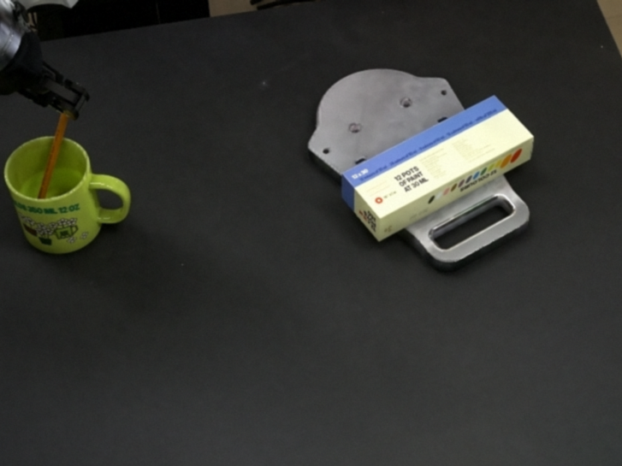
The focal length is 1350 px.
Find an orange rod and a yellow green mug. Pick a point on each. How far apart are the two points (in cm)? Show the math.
Orange rod: at (46, 183), depth ≈ 141.8 cm
Yellow green mug: at (60, 215), depth ≈ 138.5 cm
Gap across the image ≈ 4.1 cm
Depth gap = 141.8 - 138.5 = 3.3 cm
Distance = sqrt(gap across the image^2 + depth gap^2) = sqrt(4.1^2 + 3.3^2) = 5.3 cm
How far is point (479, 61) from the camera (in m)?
1.630
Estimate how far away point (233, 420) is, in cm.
133.7
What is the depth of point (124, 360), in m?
1.370
